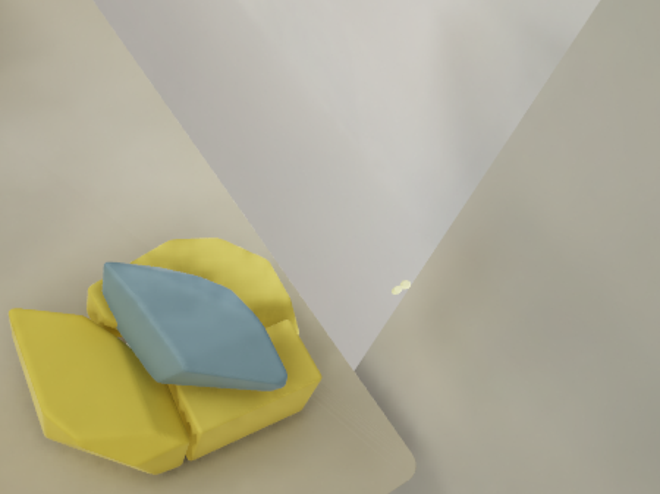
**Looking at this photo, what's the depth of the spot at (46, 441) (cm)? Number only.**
57.3

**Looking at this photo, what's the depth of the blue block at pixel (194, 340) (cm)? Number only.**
50.5

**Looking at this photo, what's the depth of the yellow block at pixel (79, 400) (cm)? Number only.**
52.6

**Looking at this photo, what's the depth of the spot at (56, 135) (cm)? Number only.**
69.6

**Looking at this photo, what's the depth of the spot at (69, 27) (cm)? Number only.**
75.5

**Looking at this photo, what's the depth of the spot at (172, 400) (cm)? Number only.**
55.3

